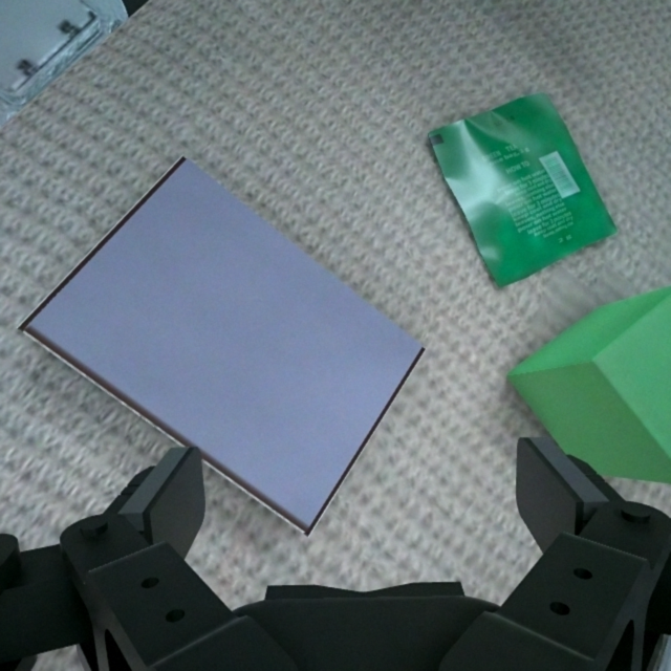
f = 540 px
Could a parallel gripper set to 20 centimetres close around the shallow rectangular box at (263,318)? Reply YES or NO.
YES
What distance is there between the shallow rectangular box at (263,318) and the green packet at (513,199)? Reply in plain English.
The distance is about 16.8 centimetres.
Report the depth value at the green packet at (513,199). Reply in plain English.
Around 29.9 centimetres.
